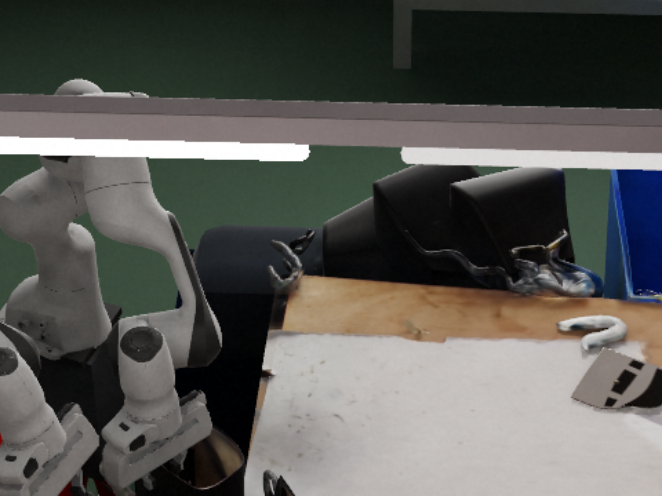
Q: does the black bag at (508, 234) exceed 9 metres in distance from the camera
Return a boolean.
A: False
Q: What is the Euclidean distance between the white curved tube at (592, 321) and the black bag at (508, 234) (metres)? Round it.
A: 0.3
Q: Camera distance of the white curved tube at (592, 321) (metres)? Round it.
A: 4.3
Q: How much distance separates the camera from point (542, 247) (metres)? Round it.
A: 4.4
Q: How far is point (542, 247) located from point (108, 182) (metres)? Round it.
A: 1.1
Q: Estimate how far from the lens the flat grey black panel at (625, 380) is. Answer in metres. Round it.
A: 4.1
